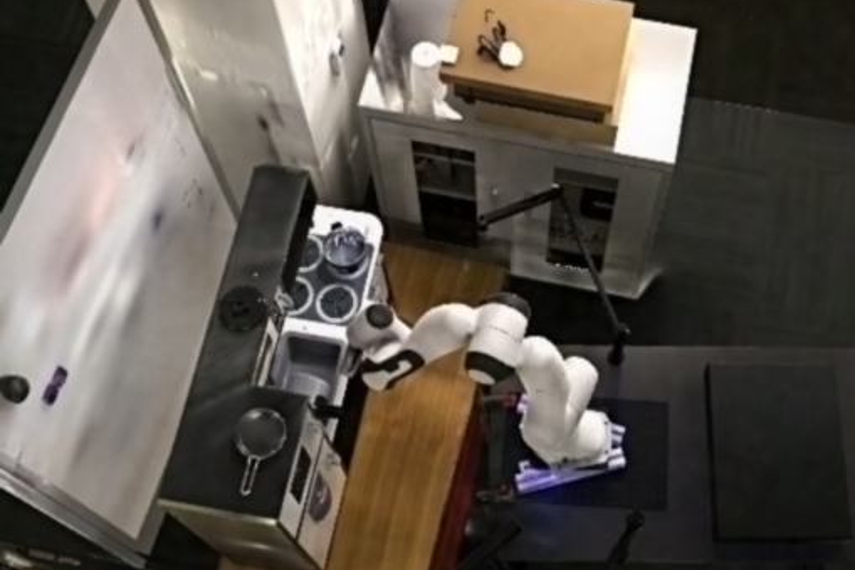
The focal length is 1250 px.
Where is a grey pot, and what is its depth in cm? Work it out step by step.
Location: (353, 251)
Edges: (324, 239), (365, 258)
Span in the image = √((365 - 324)² + (258 - 239)²) = 45 px
True span ≈ 13.3 cm
Distance = focal length · true span / span in the image = 1250 · 13.3 / 45 = 369.4 cm
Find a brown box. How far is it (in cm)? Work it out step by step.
Location: (575, 69)
Edges: (452, 25), (623, 58)
Span in the image = √((623 - 452)² + (58 - 25)²) = 174 px
True span ≈ 46.8 cm
Distance = focal length · true span / span in the image = 1250 · 46.8 / 174 = 336.2 cm
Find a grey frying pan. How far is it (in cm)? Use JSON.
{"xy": [264, 426], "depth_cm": 299.5}
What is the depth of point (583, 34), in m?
3.365
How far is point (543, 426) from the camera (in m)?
3.024
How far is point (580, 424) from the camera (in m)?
3.317
